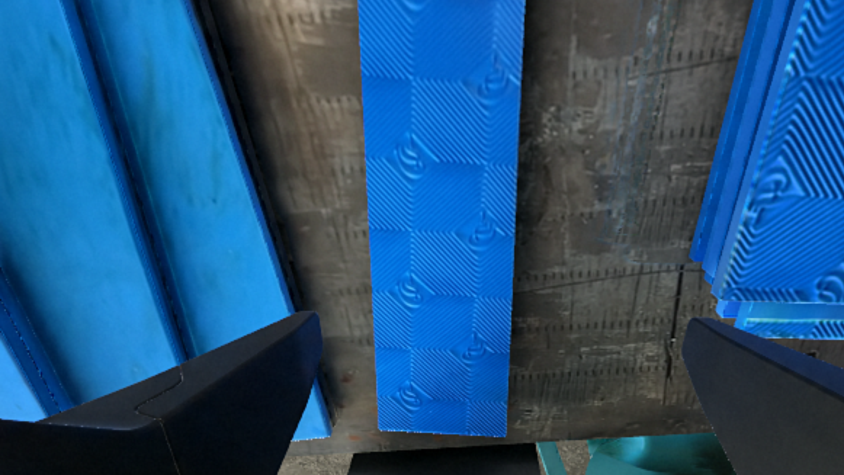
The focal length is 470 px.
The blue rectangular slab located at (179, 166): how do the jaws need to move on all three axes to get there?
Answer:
14.8 centimetres left, 1.5 centimetres up and 13.6 centimetres forward
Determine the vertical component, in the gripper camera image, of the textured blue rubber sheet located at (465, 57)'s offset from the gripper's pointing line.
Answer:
6.2 centimetres up
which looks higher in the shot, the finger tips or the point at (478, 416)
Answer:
the finger tips
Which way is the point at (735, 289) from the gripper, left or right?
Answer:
right
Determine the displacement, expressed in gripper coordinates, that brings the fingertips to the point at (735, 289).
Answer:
8.8 centimetres right, 1.4 centimetres down and 5.7 centimetres forward
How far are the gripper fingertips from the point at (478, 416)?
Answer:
18.3 centimetres
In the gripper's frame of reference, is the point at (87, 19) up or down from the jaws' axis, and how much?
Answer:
7.6 centimetres up
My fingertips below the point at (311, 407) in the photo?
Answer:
no
